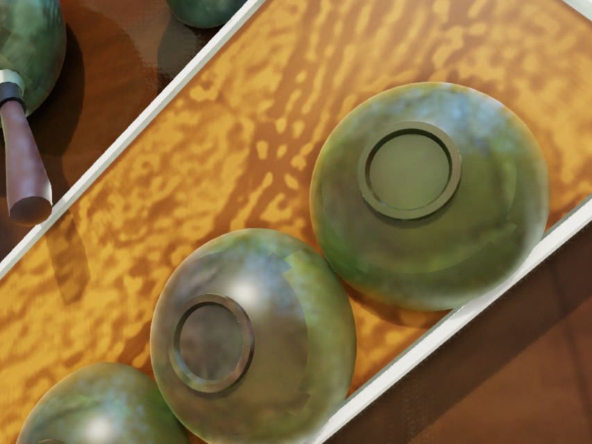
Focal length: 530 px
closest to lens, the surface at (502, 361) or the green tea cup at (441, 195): The green tea cup at (441, 195)
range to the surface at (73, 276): 23.4 cm
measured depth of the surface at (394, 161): 16.4 cm
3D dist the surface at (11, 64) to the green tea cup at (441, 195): 21.2 cm
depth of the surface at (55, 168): 28.5 cm
